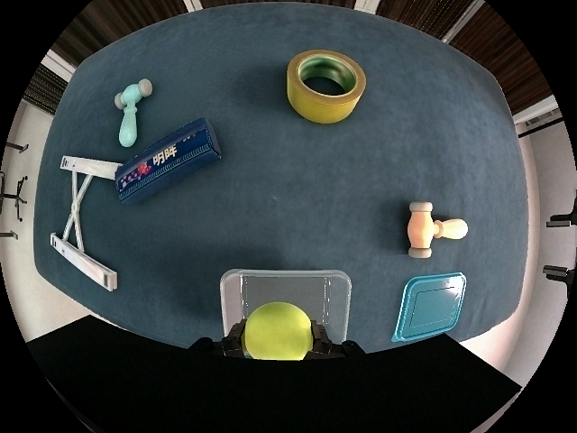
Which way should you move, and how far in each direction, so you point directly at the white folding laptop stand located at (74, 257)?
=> Left: 40.9 centimetres and up: 2.9 centimetres.
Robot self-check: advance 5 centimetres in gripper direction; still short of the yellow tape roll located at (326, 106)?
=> No.
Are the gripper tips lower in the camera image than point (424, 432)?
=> No.
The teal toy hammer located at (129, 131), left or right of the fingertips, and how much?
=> Left: 24.6 centimetres.
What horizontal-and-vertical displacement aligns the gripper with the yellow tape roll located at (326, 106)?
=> Right: 5.5 centimetres and up: 23.9 centimetres.
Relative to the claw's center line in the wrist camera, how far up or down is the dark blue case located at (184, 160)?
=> Up: 17.8 centimetres.
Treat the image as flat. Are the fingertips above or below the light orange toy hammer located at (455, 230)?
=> Below.
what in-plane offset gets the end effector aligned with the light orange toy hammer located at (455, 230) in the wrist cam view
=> Right: 25.3 centimetres and up: 8.9 centimetres.
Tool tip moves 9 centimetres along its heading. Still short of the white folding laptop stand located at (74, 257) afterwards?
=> No.
